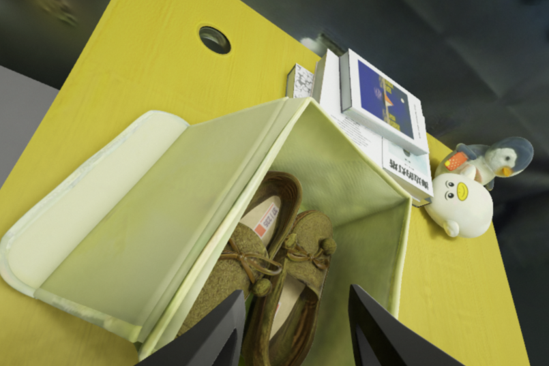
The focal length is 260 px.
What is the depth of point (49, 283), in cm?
23.3
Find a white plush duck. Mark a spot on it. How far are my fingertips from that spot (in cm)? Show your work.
Where the fingertips would meet: pixel (296, 298), depth ≈ 11.0 cm
White plush duck: pixel (471, 212), depth ≈ 62.1 cm
Forward = object depth - fingertip depth = 62.1 - 11.0 = 51.1 cm
Right of the fingertips ≈ 41.3 cm
Down from the fingertips ≈ -2.6 cm
Total distance = √(forward² + right² + down²) = √(51.1² + 41.3² + (-2.6)²) = 65.8 cm
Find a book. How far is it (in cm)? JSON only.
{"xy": [397, 119], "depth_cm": 54.1}
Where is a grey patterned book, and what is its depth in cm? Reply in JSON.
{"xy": [303, 85], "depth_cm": 50.8}
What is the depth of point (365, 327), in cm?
8.2
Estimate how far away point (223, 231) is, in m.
0.180
